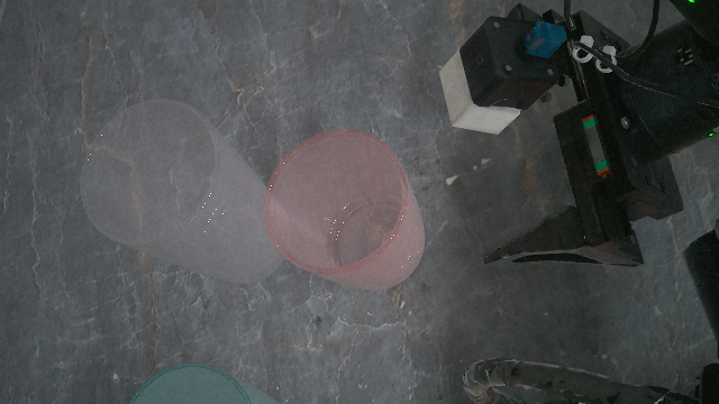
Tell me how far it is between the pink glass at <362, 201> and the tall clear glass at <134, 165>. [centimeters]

14.6

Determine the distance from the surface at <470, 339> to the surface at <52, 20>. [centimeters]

42.4

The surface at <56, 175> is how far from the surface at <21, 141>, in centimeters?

4.6

